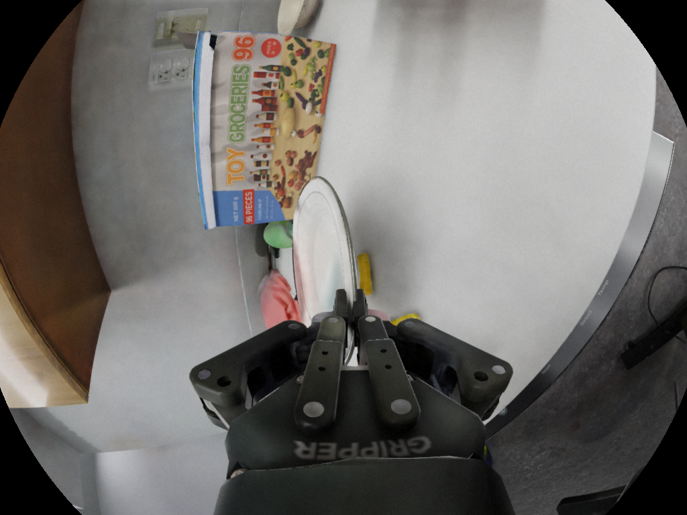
Input: Alignment to the blue play food box at column 237, row 159, two components please: lateral and vertical.
Output: 15 cm to the left; 11 cm up
Input: Horizontal alignment with the yellow toy fry at column 363, row 281 requires moving which way, left or right?
Output: Right
Input: Still short of the yellow toy fry at column 363, row 281 after the jaws advance 7.1 cm straight ahead? Return a boolean.
Output: True
